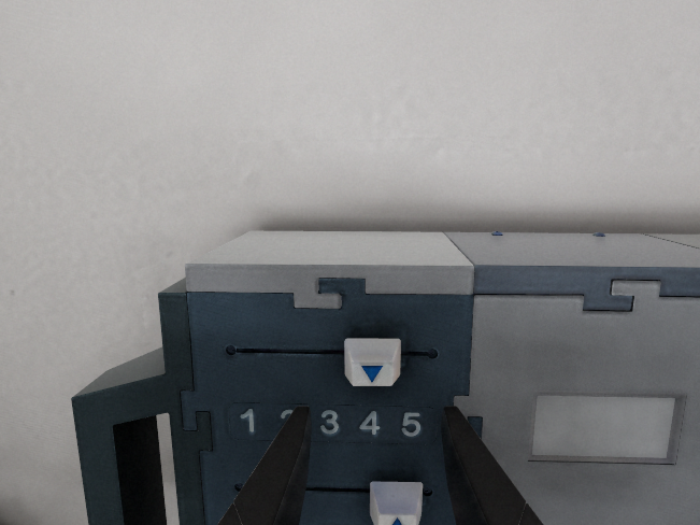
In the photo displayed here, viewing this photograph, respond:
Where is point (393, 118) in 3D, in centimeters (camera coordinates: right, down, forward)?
(2.2, -7.4, 21.7)

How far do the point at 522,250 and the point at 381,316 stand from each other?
2.59 inches

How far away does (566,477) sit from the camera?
158 millimetres

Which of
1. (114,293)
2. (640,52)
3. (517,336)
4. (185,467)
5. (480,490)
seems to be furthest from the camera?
(114,293)

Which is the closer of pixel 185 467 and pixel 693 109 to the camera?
pixel 185 467

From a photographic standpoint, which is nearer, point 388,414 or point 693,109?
point 388,414

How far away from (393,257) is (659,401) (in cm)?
10.9

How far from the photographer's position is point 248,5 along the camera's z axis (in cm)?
21.0

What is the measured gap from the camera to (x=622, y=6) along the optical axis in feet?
0.65

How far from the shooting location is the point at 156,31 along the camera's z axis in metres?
0.22

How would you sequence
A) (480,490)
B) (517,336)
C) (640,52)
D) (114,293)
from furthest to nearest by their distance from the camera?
(114,293), (640,52), (517,336), (480,490)

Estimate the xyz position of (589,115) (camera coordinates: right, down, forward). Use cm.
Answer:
(12.2, -7.5, 20.9)

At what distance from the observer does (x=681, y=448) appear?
152mm

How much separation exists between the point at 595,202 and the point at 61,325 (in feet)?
1.00

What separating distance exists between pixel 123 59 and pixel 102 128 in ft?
0.12

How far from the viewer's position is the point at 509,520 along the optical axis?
0.09 m

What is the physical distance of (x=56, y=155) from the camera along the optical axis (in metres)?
0.23

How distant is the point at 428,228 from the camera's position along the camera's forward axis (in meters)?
0.23

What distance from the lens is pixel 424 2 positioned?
0.667 feet

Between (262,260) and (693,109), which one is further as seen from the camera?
(693,109)

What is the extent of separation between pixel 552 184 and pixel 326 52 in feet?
0.44

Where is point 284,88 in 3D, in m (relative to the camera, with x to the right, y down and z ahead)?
(-0.033, -0.089, 0.217)

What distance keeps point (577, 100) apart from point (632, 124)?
1.22 inches
